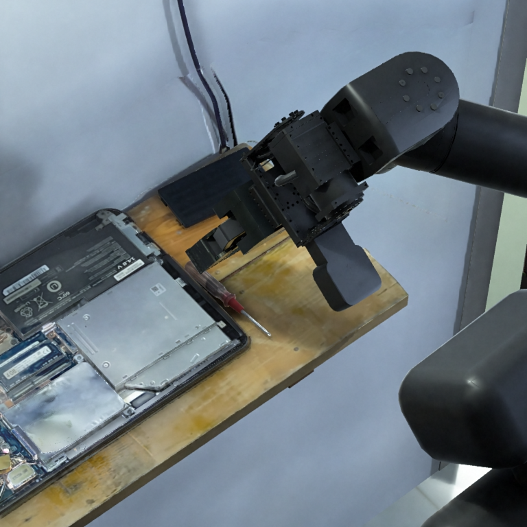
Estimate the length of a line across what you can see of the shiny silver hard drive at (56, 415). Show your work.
True size ≈ 10.0 cm
Edge pixels: (22, 438), (106, 382)
Apparent size = √((106 - 22)² + (438 - 382)²) = 101 px
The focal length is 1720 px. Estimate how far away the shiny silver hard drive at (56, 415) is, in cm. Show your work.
Distance from the camera = focal length × true size / apparent size = 1720 × 10.0 / 101 = 170.3 cm
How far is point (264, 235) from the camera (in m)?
1.606
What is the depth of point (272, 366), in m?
1.747
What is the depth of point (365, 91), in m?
1.504
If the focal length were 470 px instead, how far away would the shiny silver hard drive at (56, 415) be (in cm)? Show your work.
Distance from the camera = focal length × true size / apparent size = 470 × 10.0 / 101 = 46.5 cm
